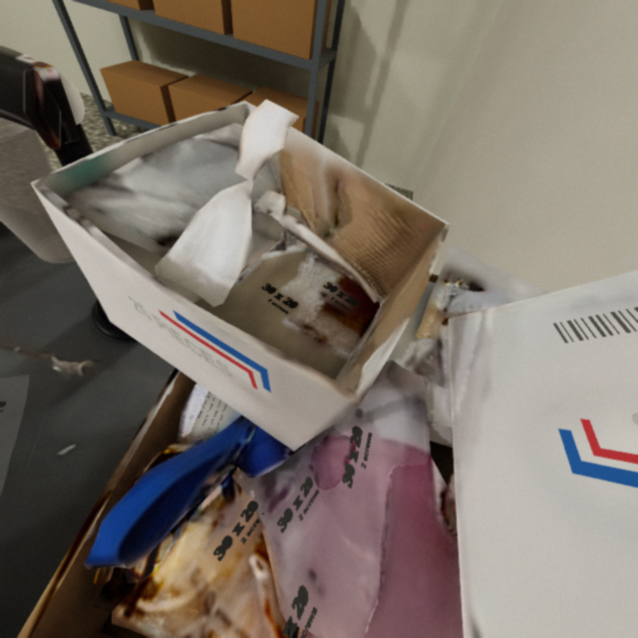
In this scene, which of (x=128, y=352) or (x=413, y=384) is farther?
(x=128, y=352)

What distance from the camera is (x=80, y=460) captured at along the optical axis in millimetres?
205

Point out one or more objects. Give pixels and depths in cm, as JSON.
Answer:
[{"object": "white carton", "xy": [310, 314], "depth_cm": 16.9}]

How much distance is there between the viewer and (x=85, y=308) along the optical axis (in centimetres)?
27.9

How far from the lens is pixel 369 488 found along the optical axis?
10.9cm

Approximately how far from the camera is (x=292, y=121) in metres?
0.101

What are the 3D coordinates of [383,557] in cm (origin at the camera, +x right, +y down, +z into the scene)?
(2.5, 9.2, 10.0)

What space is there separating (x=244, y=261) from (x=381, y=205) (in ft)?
0.288

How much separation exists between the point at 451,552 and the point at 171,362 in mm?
152

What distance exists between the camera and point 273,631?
0.359 feet

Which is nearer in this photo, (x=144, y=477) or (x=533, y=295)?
(x=144, y=477)

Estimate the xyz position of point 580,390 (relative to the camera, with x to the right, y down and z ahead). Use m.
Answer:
(0.086, 0.023, 0.085)

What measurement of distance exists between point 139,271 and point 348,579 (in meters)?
0.134

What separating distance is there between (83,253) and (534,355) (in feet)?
0.598

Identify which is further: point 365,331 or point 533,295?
point 533,295

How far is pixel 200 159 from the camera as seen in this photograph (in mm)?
136

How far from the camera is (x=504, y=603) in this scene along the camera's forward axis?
0.216 ft

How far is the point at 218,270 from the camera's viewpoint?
0.372 feet
